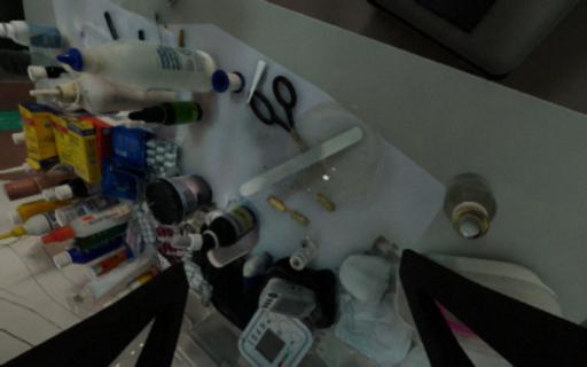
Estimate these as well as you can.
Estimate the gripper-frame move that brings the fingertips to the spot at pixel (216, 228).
left: 10.4 cm, then down: 15.3 cm, then forward: 24.5 cm
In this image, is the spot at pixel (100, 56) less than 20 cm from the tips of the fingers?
nope
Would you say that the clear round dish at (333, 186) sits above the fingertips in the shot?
yep
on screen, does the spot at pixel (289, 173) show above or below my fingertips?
above
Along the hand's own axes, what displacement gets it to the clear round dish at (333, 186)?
right: 5.9 cm, then down: 7.4 cm, then forward: 22.1 cm
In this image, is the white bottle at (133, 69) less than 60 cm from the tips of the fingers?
yep
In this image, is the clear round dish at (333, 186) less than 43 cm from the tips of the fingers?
yep
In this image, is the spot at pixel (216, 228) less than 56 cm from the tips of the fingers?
yep
